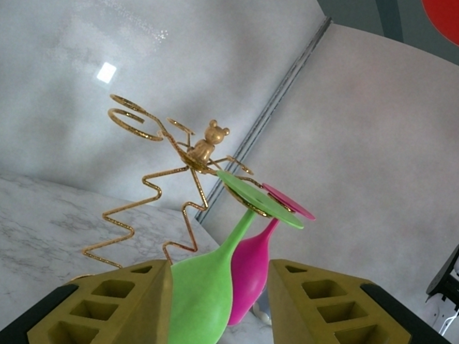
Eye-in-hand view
In the wrist camera view, aligning the jaws with the point at x=200, y=340 takes a move of 0.7 inches to the left and 4.4 inches down.
To face the point at x=125, y=105 head-on, the hand should translate 4.2 inches to the left and 1.3 inches up.
Looking down the gripper's axis, the fingertips are behind the point at x=125, y=105 by 7.9 inches.
Projected onto the approach axis, the distance from the fingertips to the gold wine glass rack seen at x=197, y=157 comes to 7.7 inches.
